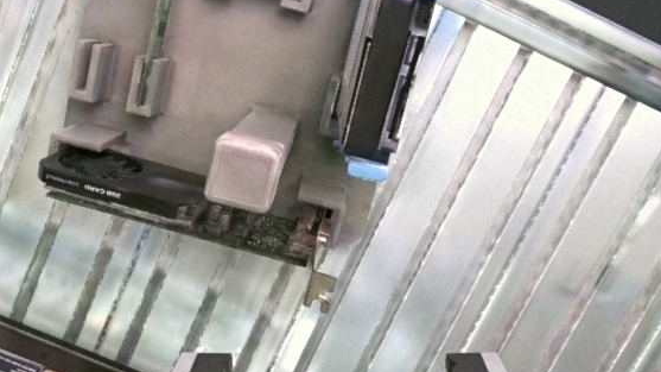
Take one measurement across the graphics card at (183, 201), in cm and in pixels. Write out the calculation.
Real size ≈ 16.5 cm
Opposite edges: (61, 149), (315, 257)
Size in the image = √((315 - 61)² + (257 - 149)²) = 276 px
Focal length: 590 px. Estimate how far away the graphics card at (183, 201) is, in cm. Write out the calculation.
Distance = focal length · real size / size in the image = 590 · 16.5 / 276 = 35.3 cm
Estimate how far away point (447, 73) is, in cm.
40.4
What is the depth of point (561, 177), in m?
0.406
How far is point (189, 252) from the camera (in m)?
0.414
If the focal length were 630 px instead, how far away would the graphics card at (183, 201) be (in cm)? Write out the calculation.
Distance = focal length · real size / size in the image = 630 · 16.5 / 276 = 37.7 cm
